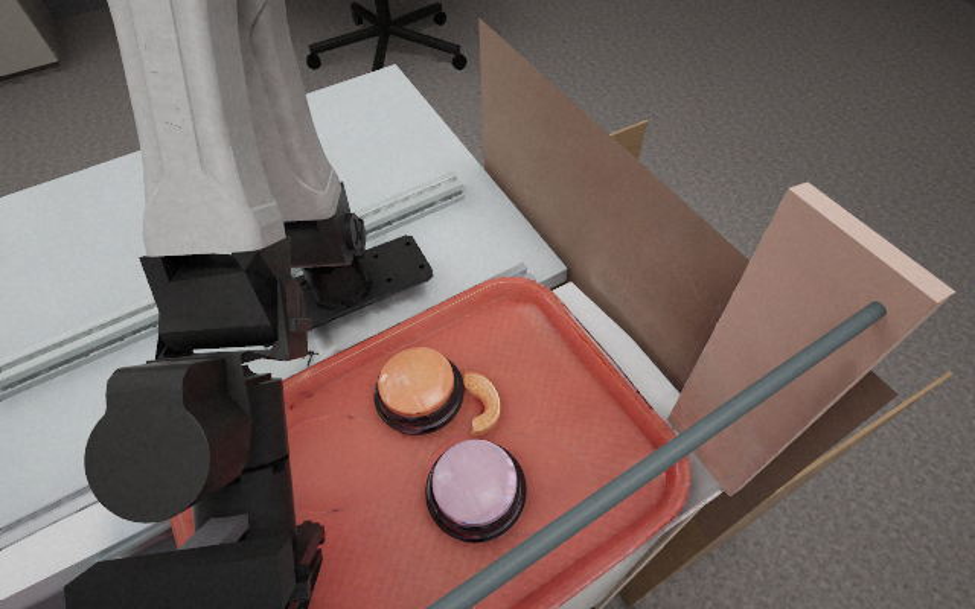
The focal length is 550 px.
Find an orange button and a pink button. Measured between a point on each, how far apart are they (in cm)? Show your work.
Orange button: at (401, 388), depth ≈ 50.6 cm
Pink button: at (456, 491), depth ≈ 45.0 cm
Gap across the image ≈ 9.2 cm
Depth gap = 50.6 - 45.0 = 5.6 cm
Distance = √(gap across the image² + depth gap²) = √(9.2² + 5.6²) = 10.8 cm
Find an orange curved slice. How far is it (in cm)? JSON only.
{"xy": [485, 425], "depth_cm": 51.1}
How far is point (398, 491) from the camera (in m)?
0.491
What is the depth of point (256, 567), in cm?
24.9
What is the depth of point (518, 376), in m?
0.555
